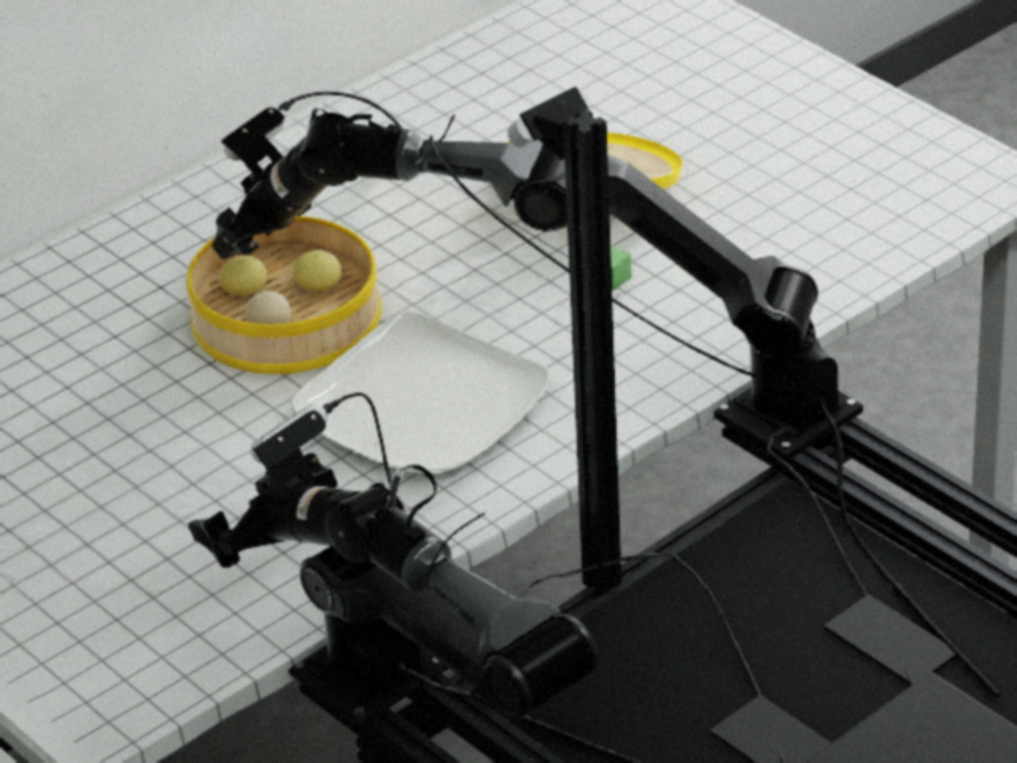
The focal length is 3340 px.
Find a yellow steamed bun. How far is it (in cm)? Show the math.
Position in the image: (313, 264)
Opposite edges: (292, 270), (341, 270)
Size in pixels = 341 - 292 = 49 px
Physical size ≈ 5.7 cm
Depth = focal length · physical size / size in pixels = 3340 · 5.7 / 49 = 388.5 cm
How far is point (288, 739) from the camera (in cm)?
438.5
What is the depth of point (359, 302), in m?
3.777
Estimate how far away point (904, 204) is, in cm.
398.1
